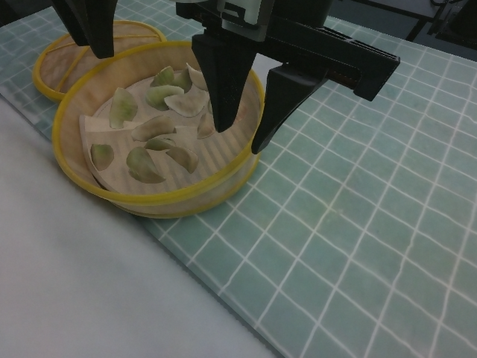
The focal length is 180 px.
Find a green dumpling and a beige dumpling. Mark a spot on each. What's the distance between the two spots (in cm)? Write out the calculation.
Green dumpling: at (98, 152), depth: about 22.8 cm
Beige dumpling: at (191, 158), depth: about 22.2 cm
Difference across the image: about 11.7 cm
Depth difference = 22.8 - 22.2 = 0.6 cm
Distance = sqrt(difference across the image^2 + depth difference^2) = sqrt(11.7^2 + 0.6^2) = 11.7 cm
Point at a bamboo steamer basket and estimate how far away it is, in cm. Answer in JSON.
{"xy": [220, 189], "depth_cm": 20.6}
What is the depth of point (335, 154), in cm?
27.1
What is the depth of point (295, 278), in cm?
20.4
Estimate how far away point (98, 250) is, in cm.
10.9
